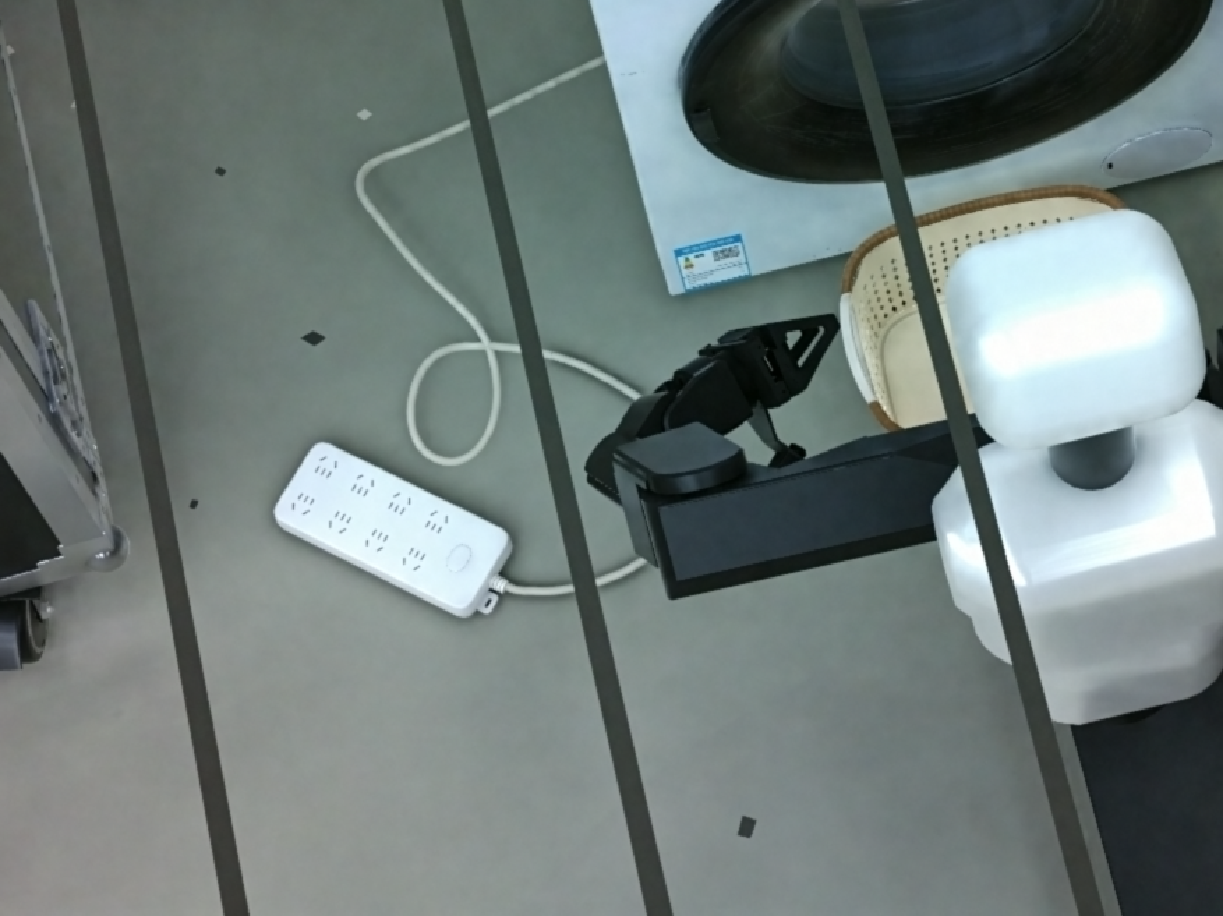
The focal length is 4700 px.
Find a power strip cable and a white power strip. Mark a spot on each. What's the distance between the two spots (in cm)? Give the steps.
Power strip cable: at (420, 372), depth ≈ 457.0 cm
White power strip: at (420, 562), depth ≈ 448.4 cm
Difference across the image ≈ 17.8 cm
Depth difference = 457.0 - 448.4 = 8.6 cm
Distance = √(difference across the image² + depth difference²) = √(17.8² + 8.6²) = 19.8 cm
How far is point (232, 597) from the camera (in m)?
4.522
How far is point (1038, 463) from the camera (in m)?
3.613
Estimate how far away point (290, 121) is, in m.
4.728
